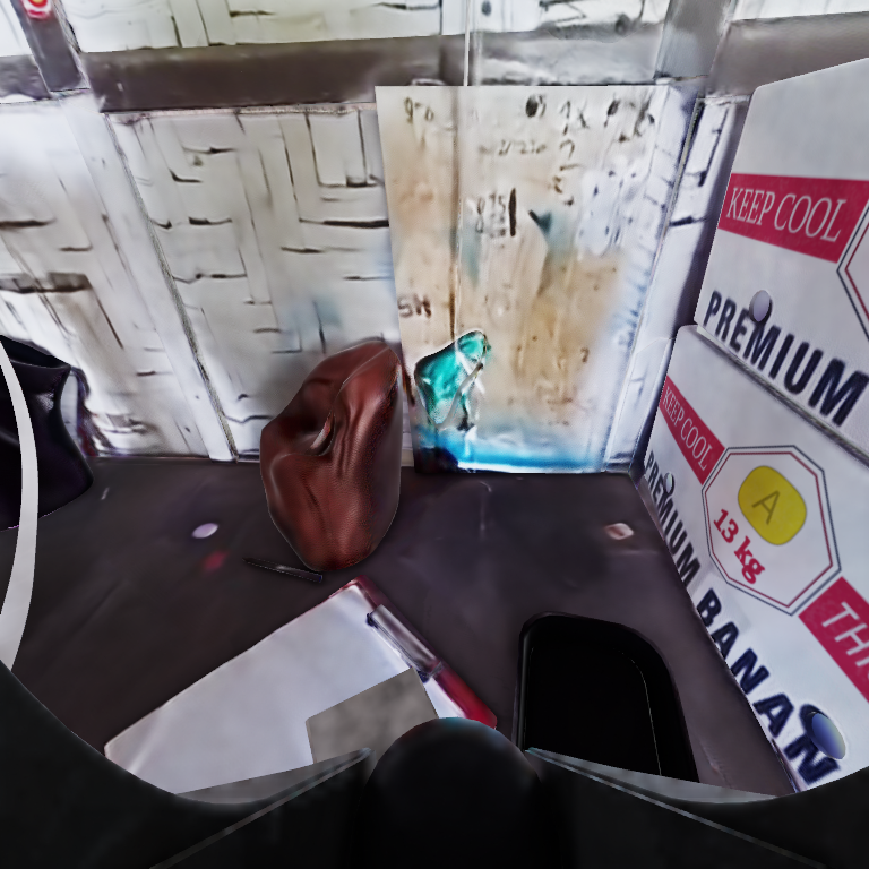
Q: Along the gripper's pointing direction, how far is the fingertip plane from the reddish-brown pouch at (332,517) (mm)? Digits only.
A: 383
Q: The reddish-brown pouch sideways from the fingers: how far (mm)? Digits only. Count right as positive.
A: -125
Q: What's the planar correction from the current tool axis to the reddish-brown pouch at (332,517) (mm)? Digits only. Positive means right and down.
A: (-125, 77)
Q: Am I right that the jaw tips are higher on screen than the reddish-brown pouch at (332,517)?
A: no
